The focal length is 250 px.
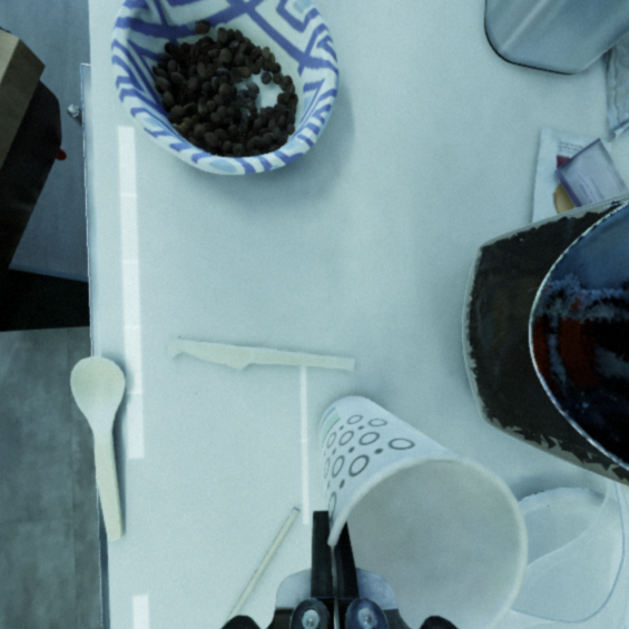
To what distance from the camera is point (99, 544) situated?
0.775 ft

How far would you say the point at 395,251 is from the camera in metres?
0.226

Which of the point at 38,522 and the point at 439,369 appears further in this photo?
the point at 38,522

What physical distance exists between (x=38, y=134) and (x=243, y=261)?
14.73 inches

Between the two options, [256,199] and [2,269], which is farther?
[2,269]

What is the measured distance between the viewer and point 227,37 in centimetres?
19.4

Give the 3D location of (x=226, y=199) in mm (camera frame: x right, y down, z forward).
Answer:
(-73, -93, 207)

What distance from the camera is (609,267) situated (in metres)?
0.105

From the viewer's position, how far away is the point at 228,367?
0.674 feet

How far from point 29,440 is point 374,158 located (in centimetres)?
148.6

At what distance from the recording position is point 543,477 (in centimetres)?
24.4

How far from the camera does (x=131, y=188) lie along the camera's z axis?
0.648ft

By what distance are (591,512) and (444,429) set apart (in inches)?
6.58

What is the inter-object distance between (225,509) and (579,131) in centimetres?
48.0

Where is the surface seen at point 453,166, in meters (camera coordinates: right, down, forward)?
(0.127, -0.135, 0.235)

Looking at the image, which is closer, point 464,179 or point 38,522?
point 464,179

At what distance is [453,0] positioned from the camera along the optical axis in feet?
0.776
